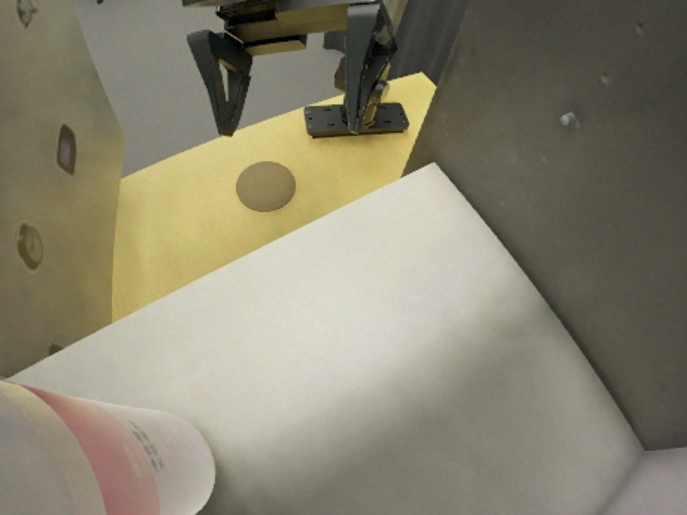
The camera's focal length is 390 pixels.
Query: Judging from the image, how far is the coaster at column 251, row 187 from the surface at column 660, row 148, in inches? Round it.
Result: 23 inches.
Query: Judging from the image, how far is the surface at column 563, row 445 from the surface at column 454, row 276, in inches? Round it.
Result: 5 inches.
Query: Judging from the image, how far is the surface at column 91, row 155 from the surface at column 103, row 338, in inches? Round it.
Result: 11 inches.
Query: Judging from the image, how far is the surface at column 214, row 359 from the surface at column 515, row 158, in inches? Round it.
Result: 8 inches.
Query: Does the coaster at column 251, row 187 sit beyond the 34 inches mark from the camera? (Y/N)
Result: N.
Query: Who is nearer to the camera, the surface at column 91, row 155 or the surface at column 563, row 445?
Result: The surface at column 563, row 445.
